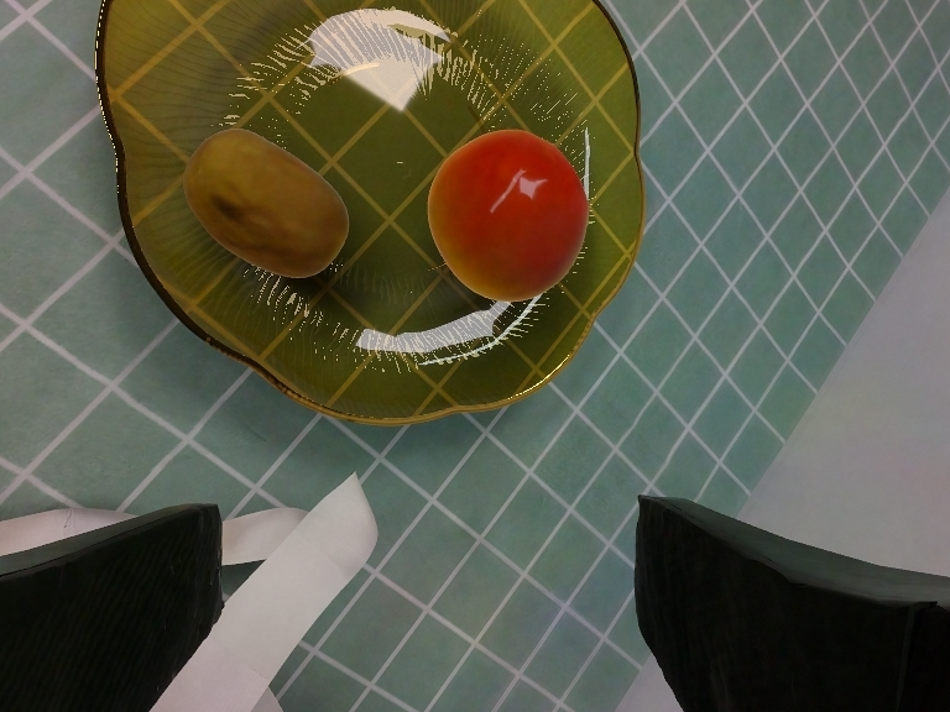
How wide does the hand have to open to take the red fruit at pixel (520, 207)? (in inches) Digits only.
2.6
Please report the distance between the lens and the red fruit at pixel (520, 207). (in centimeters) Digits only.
21.9
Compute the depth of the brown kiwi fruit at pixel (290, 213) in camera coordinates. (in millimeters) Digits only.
210
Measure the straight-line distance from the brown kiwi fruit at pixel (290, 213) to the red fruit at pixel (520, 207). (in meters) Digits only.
0.089
